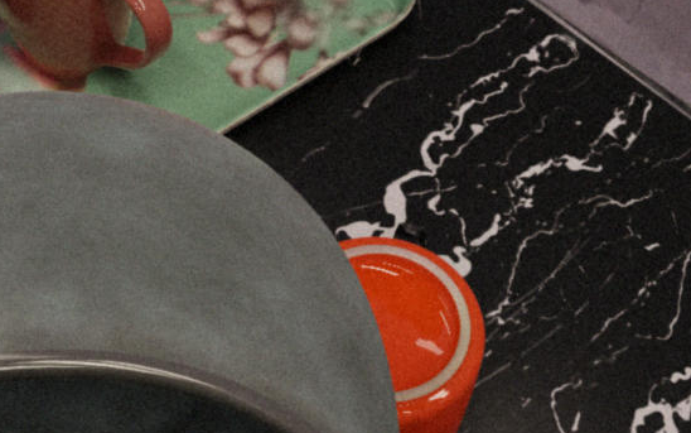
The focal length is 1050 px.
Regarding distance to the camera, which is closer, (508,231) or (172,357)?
(172,357)

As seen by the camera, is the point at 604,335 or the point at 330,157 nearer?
the point at 604,335

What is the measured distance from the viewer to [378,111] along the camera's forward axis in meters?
0.578

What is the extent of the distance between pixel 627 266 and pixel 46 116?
0.441m

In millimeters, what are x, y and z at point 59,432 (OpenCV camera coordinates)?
(-53, 40, 197)

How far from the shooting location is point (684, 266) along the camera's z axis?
539mm

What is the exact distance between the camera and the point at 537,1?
662 millimetres

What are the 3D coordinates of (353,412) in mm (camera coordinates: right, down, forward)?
(1, 23, 123)

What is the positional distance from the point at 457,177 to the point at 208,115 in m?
0.135

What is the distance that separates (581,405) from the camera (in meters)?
0.489

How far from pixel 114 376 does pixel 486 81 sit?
514 mm

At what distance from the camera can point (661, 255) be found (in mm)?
542

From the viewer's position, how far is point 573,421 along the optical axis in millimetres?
484

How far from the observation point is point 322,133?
0.566 meters

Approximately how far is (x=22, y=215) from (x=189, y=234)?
0.061 feet

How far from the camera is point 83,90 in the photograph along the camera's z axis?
0.562 metres
